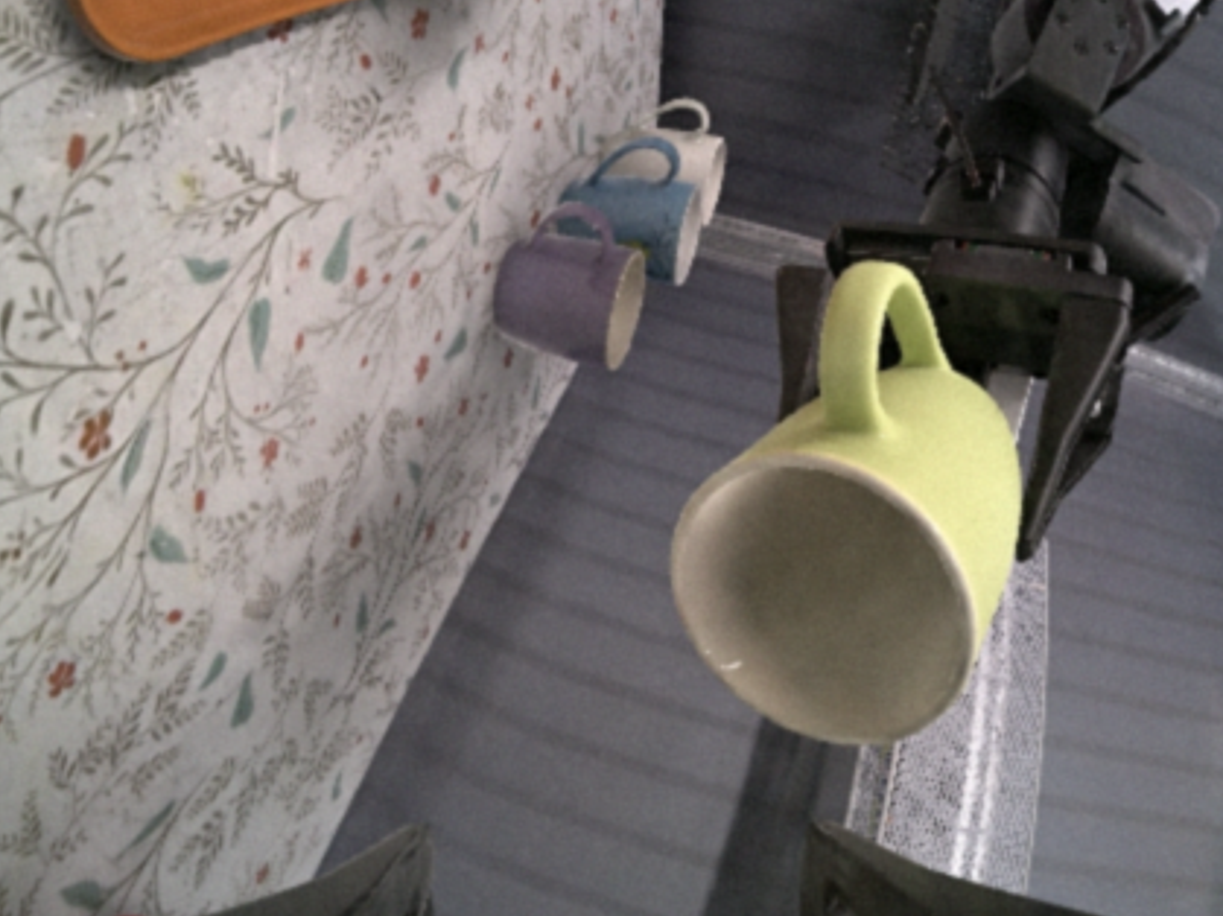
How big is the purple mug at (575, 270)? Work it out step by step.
Physical size ~ 10.4 cm
Opposite edges: (548, 352), (596, 210)
Size in pixels = sqrt((596 - 548)**2 + (352 - 210)**2) = 150 px
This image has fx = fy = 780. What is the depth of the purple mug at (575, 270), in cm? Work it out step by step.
Depth = focal length * physical size / size in pixels = 780 * 10.4 / 150 = 54.1 cm
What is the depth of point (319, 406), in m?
0.36
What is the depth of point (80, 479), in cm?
22.3
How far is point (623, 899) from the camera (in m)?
0.51
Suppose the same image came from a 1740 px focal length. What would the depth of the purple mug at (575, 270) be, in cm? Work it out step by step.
Depth = focal length * physical size / size in pixels = 1740 * 10.4 / 150 = 120.6 cm
